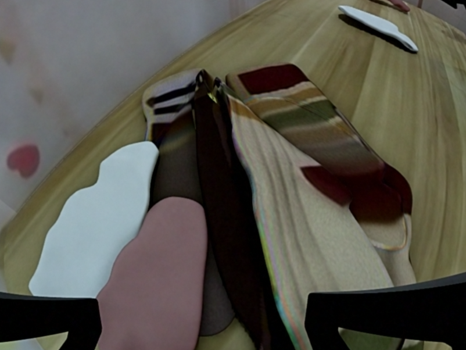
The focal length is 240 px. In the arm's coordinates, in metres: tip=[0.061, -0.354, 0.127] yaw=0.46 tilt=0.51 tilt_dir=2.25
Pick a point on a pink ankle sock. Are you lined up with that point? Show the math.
Pink ankle sock: at (139, 343)
Going straight down, the gripper lands at: (217, 316)
Gap right in the image ~ -0.042 m
Gap up in the image ~ -0.018 m
Image right, in the arm's axes = (cos(yaw), sin(yaw)) = (cos(0.46), sin(0.46)) = (0.896, 0.444)
Image up, in the arm's axes = (-sin(yaw), cos(yaw)) = (-0.444, 0.896)
Move = gap right * image right + gap up * image up = -0.042 * (0.896, 0.444) + (-0.018) * (-0.444, 0.896) = (-0.030, -0.035) m
New position = tip + move = (0.061, -0.354) + (-0.030, -0.035) = (0.031, -0.389) m
Length of the move = sqrt((-0.030)**2 + (-0.035)**2) = 0.046 m
Lined up (within 0.02 m)? 0.046 >= 0.02, so no
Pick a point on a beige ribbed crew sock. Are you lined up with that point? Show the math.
Beige ribbed crew sock: at (316, 208)
Going straight down, the gripper lands at: (217, 316)
Gap right in the image ~ 0.061 m
Gap up in the image ~ 0.057 m
Image right, in the arm's axes = (cos(yaw), sin(yaw)) = (cos(0.46), sin(0.46)) = (0.896, 0.444)
Image up, in the arm's axes = (-sin(yaw), cos(yaw)) = (-0.444, 0.896)
Move = gap right * image right + gap up * image up = 0.061 * (0.896, 0.444) + 0.057 * (-0.444, 0.896) = (0.029, 0.078) m
New position = tip + move = (0.061, -0.354) + (0.029, 0.078) = (0.090, -0.276) m
Length of the move = sqrt(0.029**2 + 0.078**2) = 0.083 m
Lined up (within 0.02 m)? 0.083 >= 0.02, so no
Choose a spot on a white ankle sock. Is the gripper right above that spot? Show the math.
White ankle sock: at (389, 31)
Going straight down, the gripper lands at: (217, 316)
Gap right in the image ~ 0.285 m
Gap up in the image ~ 0.336 m
Image right, in the arm's axes = (cos(yaw), sin(yaw)) = (cos(0.46), sin(0.46)) = (0.896, 0.444)
Image up, in the arm's axes = (-sin(yaw), cos(yaw)) = (-0.444, 0.896)
Move = gap right * image right + gap up * image up = 0.285 * (0.896, 0.444) + 0.336 * (-0.444, 0.896) = (0.106, 0.428) m
New position = tip + move = (0.061, -0.354) + (0.106, 0.428) = (0.167, 0.074) m
Length of the move = sqrt(0.106**2 + 0.428**2) = 0.441 m
Lined up (within 0.02 m)? 0.441 >= 0.02, so no
